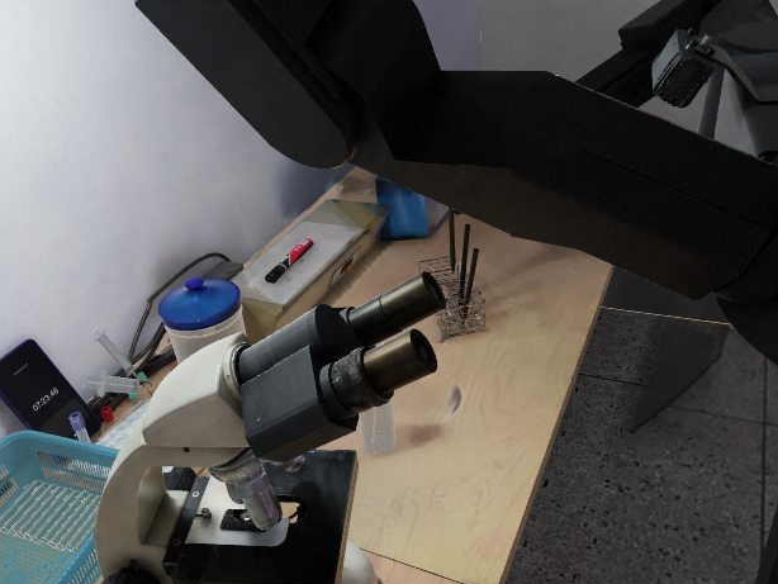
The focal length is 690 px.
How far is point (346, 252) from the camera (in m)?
1.156
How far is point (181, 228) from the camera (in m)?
1.152
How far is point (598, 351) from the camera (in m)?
2.460
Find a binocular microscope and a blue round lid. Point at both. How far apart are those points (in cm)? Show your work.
Binocular microscope: at (299, 373), depth ≈ 41.8 cm
Blue round lid: at (189, 312), depth ≈ 90.0 cm
Difference across the image ≈ 14.9 cm
Depth difference = 90.0 - 41.8 = 48.2 cm
Straight-line distance = √(difference across the image² + depth difference²) = √(14.9² + 48.2²) = 50.5 cm
